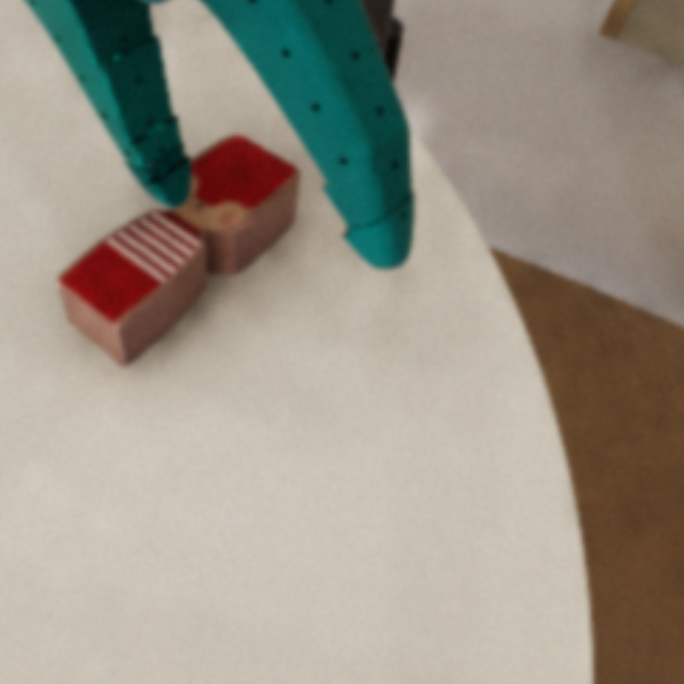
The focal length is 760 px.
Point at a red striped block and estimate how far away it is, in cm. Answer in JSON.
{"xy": [154, 298], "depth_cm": 18.5}
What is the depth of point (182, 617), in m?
0.17
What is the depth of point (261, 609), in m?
0.17
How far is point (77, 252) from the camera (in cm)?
21.6
